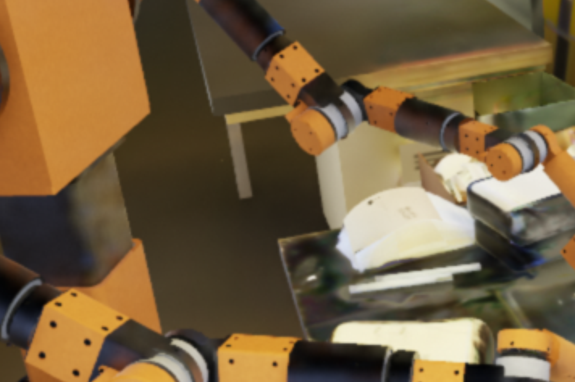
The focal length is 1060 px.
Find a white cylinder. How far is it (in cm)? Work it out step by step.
Pixel: (462, 269)
Edge pixels: (374, 280), (481, 266)
Span in the image = √((481 − 374)² + (280 − 266)²) = 108 px
True span ≈ 15.6 cm
Depth = focal length × true span / span in the image = 1060 × 15.6 / 108 = 153.1 cm
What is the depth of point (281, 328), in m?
2.927
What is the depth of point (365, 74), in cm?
250.8
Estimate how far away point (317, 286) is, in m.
1.544
